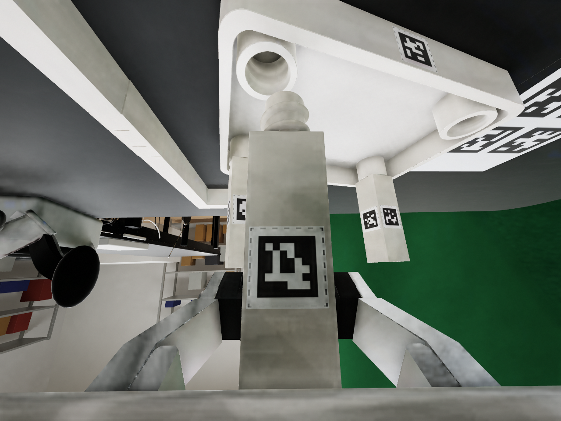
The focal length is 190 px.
(1) Report the depth value at the white desk leg seen at (289, 217). Report lengths in m. Leave out the unit.
Solution: 0.067
(2) For this image, is the spot at (320, 83) less than 0.2 m away from the camera? Reply YES or NO.
Solution: YES
(3) Please determine whether the spot at (507, 373) is closer to the camera than the spot at (217, 138). Reply YES or NO.
Solution: NO
(4) Find the depth of the spot at (551, 280). Report lengths in m. Leave out the unit.
Solution: 0.695
(5) the camera and the spot at (119, 170) less than 0.2 m apart? Reply YES or NO.
Solution: NO
(6) What's the distance to the spot at (31, 154) from the camera position, in m? Leave out the unit.
Solution: 0.214
(7) Tell me how far into the scene the spot at (480, 269) sits, measured from the camera. Report lengths in m. Leave out the unit.
Solution: 0.743
(8) Q: distance between the white desk leg seen at (289, 217) and the spot at (551, 280), in m? Leave out the unit.
Solution: 1.205
